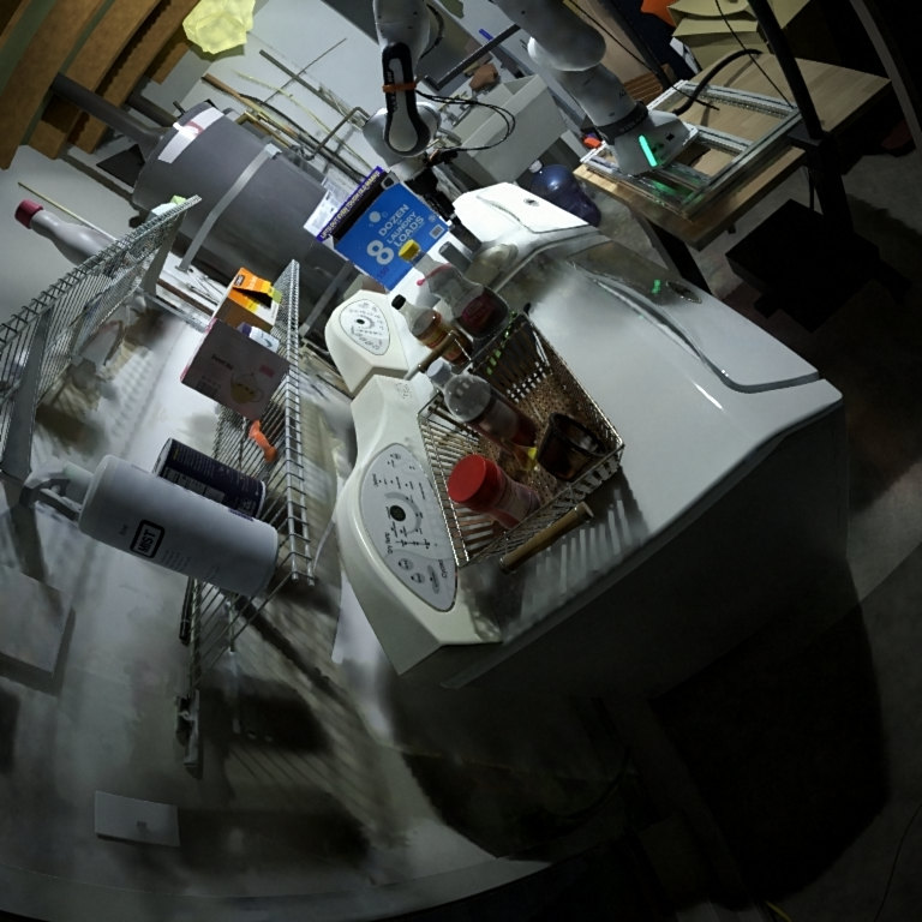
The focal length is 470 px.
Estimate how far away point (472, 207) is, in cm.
130.8
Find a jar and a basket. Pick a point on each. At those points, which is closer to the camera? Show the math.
Jar: pixel (524, 503), depth: about 61.5 cm
Basket: pixel (521, 556), depth: about 46.8 cm
Compare the depths: 46.8 < 61.5
Answer: basket
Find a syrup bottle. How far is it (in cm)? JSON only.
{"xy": [456, 292], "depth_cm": 84.8}
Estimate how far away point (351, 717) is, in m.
0.709
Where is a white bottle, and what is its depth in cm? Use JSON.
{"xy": [185, 521], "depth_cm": 38.3}
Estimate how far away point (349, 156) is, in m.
2.229
